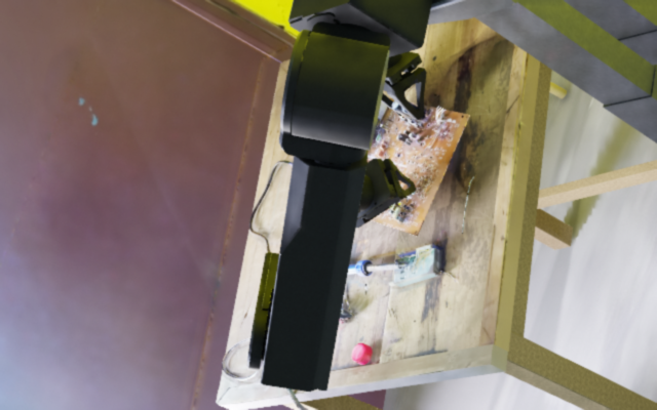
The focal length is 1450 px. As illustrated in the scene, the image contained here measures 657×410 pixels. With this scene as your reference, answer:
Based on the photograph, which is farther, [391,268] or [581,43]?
[391,268]

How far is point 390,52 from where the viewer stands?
1684 millimetres

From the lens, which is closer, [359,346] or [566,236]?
[359,346]

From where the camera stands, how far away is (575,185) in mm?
2828

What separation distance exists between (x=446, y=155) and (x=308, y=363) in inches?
20.11

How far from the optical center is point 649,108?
181.6cm

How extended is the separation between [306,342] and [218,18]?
4.896 ft

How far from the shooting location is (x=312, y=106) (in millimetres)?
1590

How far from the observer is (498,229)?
2083 millimetres

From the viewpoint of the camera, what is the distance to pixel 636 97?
5.913 feet

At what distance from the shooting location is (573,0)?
179.9 cm

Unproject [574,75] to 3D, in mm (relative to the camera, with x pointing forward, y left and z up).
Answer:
(1780, -303, 160)

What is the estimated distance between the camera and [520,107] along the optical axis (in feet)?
7.047

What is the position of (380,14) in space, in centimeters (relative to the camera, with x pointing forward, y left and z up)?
(161.5, -5.8, 21.3)

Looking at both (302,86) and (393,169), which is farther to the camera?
(393,169)

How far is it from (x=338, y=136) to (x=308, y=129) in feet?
0.112

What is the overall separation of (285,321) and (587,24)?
0.508 metres
